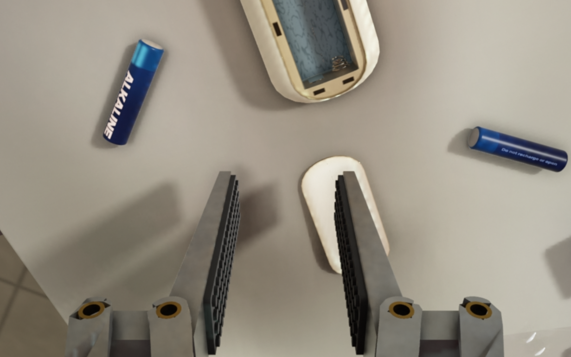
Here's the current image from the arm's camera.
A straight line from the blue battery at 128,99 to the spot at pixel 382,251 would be 11.7 centimeters long.
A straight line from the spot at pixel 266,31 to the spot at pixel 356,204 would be 7.1 centimeters long.
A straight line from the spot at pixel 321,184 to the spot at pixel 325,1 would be 7.8 centimeters long.
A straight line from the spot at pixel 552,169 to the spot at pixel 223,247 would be 15.6 centimeters long.
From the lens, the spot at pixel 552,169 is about 23.0 centimeters away.
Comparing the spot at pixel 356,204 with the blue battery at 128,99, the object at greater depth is the blue battery at 128,99.
